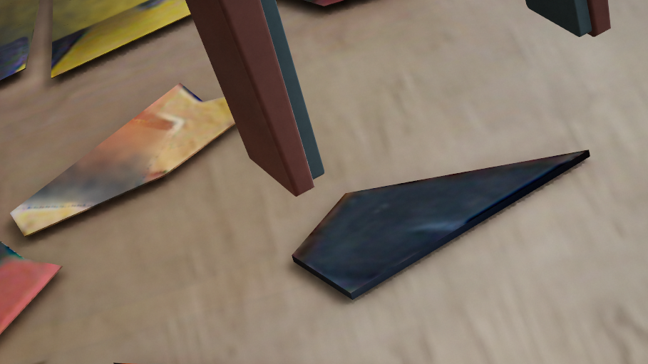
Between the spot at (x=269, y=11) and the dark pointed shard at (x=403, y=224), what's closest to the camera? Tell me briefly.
The spot at (x=269, y=11).
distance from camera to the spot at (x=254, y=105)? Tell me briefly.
36.7 cm from the camera.
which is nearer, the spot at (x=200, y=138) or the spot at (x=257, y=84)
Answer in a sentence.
That would be the spot at (x=257, y=84).
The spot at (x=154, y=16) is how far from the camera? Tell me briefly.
51.8 cm or so.
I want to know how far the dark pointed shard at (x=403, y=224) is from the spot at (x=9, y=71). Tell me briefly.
Just about 14.3 cm.
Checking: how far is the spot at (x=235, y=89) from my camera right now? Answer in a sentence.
The spot at (x=235, y=89) sits about 37.3 cm away.
